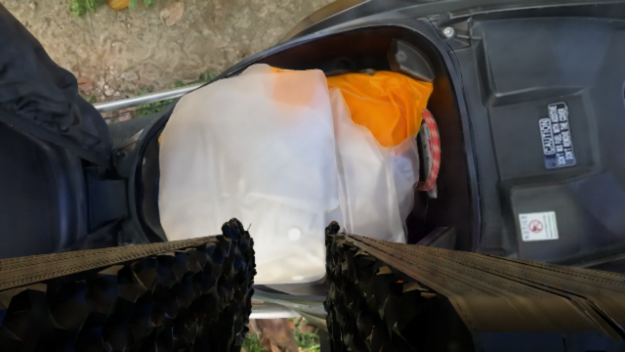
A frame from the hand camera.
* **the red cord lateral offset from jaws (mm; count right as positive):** 152
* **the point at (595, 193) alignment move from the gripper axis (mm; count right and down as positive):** (278, 76)
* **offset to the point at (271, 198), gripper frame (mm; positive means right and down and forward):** (-35, 87, 288)
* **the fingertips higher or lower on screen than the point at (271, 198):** lower
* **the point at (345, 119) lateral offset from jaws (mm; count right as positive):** 43
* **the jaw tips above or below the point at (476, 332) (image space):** above
